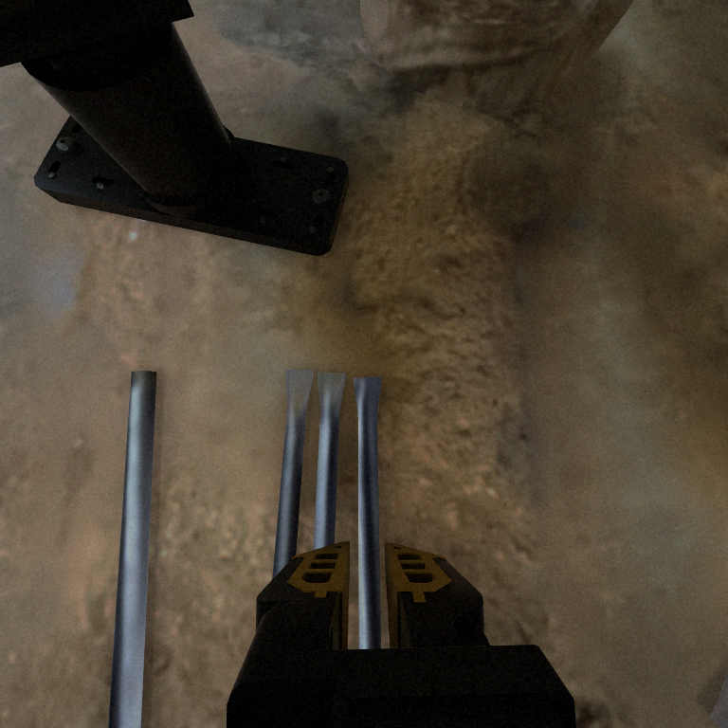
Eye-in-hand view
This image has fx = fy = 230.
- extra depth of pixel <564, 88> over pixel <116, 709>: 88 mm
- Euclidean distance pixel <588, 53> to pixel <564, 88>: 22 mm
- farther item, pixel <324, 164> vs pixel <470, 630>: pixel <324, 164>
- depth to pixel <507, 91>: 177 mm
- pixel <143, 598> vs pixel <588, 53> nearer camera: pixel <143, 598>
